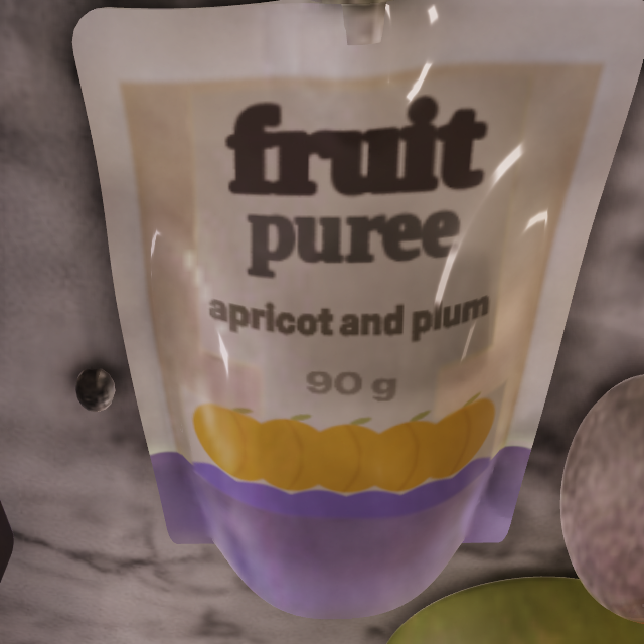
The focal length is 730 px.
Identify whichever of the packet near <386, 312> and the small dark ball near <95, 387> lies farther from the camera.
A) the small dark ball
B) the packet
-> A
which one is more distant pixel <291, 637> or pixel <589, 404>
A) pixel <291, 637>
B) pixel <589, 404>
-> A
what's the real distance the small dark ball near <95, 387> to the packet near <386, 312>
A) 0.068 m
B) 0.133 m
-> A
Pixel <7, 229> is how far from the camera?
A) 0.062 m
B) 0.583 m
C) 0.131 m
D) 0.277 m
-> C
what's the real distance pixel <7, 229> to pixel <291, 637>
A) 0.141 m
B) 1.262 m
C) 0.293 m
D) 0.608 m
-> A
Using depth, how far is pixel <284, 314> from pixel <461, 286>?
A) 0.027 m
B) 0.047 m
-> A
